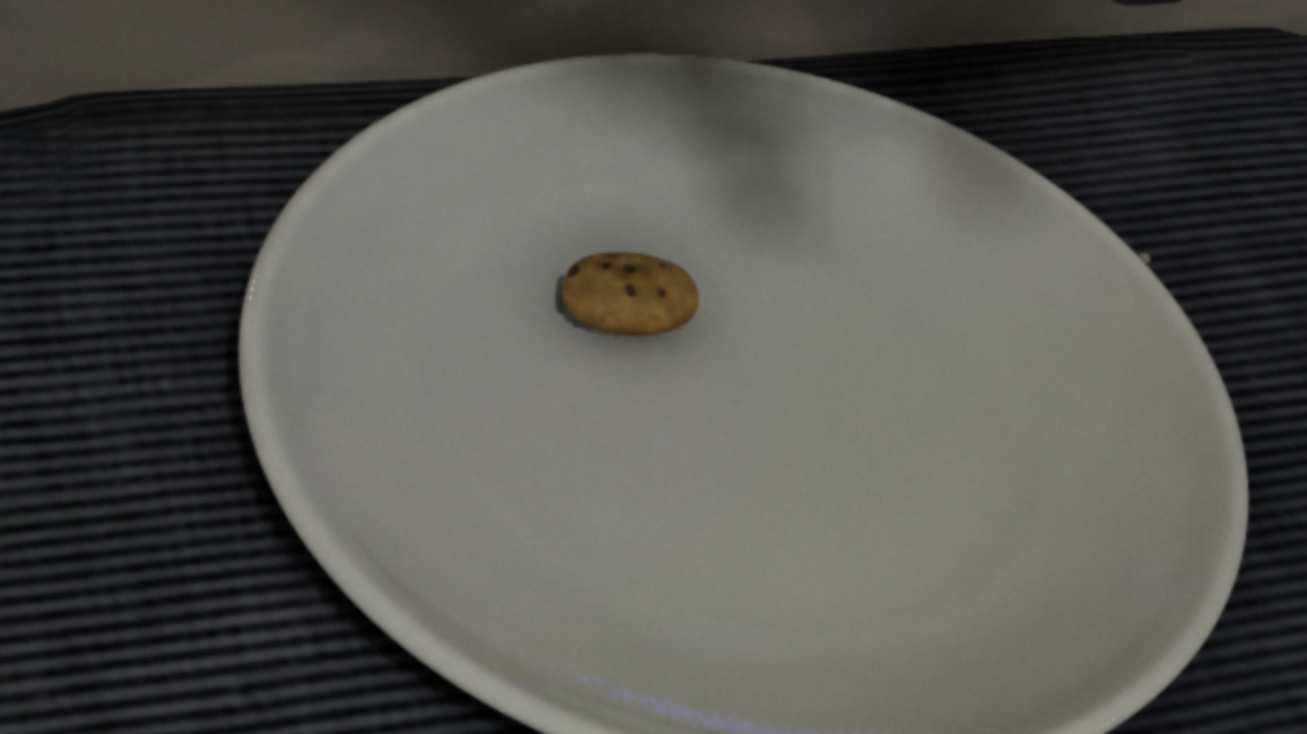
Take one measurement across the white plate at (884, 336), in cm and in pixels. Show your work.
True size ≈ 13.7 cm
Edge pixels: (253, 263), (1232, 589)
Size in the image = √((1232 - 253)² + (589 - 263)²) = 1032 px
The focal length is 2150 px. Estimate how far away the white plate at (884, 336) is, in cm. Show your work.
Depth = focal length × true size / size in the image = 2150 × 13.7 / 1032 = 28.5 cm
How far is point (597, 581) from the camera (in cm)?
27.5
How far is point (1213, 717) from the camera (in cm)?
28.2
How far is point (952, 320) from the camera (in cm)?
32.0
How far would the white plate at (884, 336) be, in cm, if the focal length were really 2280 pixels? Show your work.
Depth = focal length × true size / size in the image = 2280 × 13.7 / 1032 = 30.3 cm
